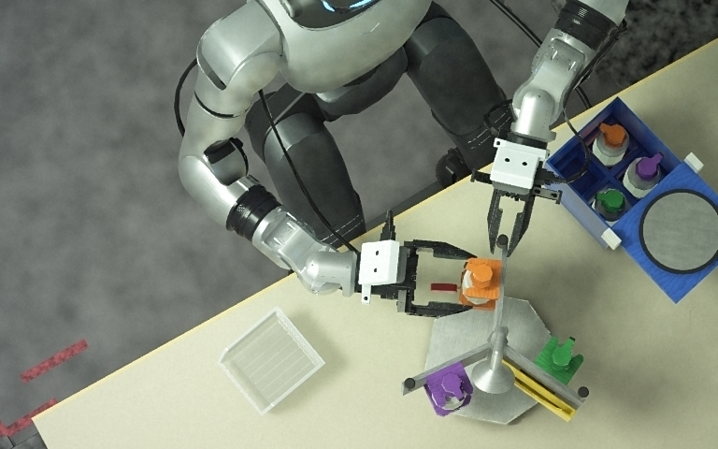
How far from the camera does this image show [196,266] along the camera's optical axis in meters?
3.662

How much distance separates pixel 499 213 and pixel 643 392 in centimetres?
34.3

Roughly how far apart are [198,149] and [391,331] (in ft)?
1.144

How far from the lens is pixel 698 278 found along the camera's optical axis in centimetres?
273.2

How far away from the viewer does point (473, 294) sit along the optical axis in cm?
267.2

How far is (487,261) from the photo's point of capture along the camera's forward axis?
2679 millimetres

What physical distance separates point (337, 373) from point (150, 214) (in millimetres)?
914

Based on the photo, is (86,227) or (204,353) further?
(86,227)

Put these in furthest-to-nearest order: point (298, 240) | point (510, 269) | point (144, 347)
point (144, 347)
point (510, 269)
point (298, 240)

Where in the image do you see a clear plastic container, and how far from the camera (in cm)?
(267, 350), 284.4 cm

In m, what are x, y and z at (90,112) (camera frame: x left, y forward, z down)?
(0.436, 3.707, -0.181)

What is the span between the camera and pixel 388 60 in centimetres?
294.9

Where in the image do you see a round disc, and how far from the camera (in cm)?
[667, 229], 273.9 cm

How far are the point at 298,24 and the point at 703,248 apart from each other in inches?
22.10

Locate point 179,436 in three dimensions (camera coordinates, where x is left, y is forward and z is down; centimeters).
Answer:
(22.2, 283.0, 26.2)

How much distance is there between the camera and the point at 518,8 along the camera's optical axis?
3729 mm

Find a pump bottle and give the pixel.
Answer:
(478, 274)

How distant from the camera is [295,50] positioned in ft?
8.556

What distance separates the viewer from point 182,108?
3.707 metres
